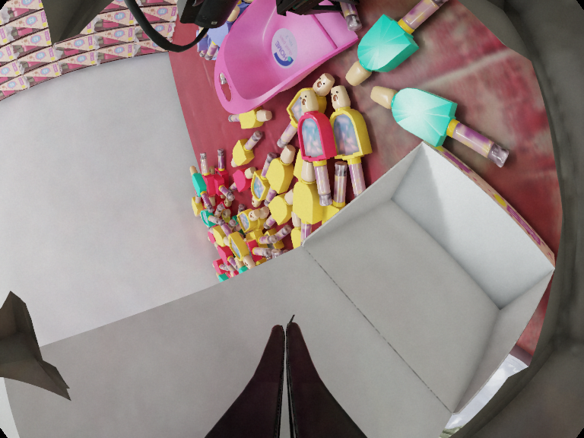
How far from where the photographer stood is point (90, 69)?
77.4 cm

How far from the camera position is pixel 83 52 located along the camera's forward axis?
65.2 cm

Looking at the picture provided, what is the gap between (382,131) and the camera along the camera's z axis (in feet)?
1.057

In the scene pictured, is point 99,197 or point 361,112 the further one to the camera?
point 99,197

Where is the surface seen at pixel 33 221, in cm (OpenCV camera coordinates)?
(-106.8, 1.1, 61.8)

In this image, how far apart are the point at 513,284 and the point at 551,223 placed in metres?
0.085

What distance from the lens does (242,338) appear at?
0.155 meters

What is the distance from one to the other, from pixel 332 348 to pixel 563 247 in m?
0.182

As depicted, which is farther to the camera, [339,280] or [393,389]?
[339,280]

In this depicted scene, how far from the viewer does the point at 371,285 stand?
21.0 cm

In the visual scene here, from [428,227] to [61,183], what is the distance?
4.012 feet

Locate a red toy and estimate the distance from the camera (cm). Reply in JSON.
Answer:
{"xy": [220, 187], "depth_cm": 77.1}

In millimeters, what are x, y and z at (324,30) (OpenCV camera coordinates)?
(52, -304, 315)

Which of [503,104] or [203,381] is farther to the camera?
[503,104]

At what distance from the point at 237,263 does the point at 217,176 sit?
0.969ft

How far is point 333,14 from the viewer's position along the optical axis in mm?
291

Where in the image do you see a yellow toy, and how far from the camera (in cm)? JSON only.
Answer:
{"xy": [348, 135], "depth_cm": 34.8}

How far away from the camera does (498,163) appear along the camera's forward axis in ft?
0.631

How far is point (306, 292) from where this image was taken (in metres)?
0.194
